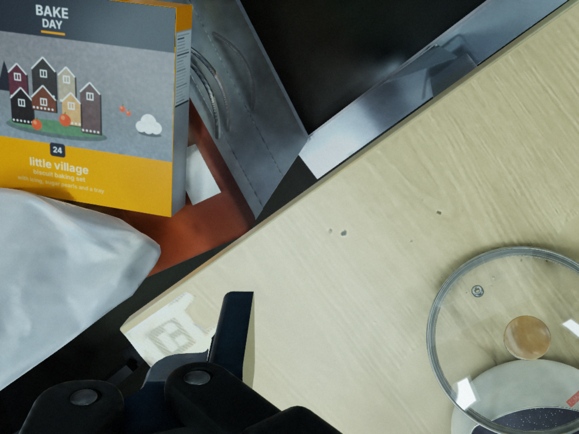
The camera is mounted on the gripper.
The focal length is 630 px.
Is the surface at 558,65 farther from the camera than the surface at 241,280, or is it the other way around?
(1) the surface at 241,280 (2) the surface at 558,65
Answer: 1
From the camera's point of view, is the surface at 125,283 or the surface at 305,426 farther away?
(1) the surface at 305,426 (2) the surface at 125,283
Answer: 2
From the viewpoint of this shot, is the surface at 277,241 under 370mm away?
(1) Yes (2) No
Answer: 2
What's the range from the camera to the surface at 448,181?
(1) 1060mm (2) 571mm (3) 307mm (4) 1970mm
Answer: 2
is the surface at 1,300 closer than 1000mm to the camera
(1) Yes (2) No
Answer: 1
I'd like to know the distance between the surface at 1,300 and the surface at 125,283.
(1) 197mm (2) 139mm
Answer: 2
